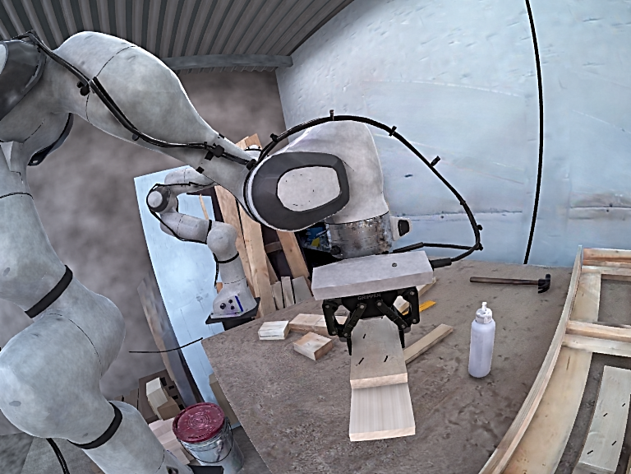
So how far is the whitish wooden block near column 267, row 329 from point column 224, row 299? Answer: 31.6 centimeters
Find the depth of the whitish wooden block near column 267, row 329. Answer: 92.1 centimeters
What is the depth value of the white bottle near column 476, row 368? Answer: 49.9 centimeters
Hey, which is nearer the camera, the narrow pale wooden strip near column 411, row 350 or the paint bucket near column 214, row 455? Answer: the narrow pale wooden strip
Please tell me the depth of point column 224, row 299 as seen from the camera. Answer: 113.6 centimeters
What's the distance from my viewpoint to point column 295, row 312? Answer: 110.5 centimeters
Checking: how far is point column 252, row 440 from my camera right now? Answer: 47.2 centimeters
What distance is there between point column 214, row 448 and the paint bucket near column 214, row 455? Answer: 6.7 centimeters
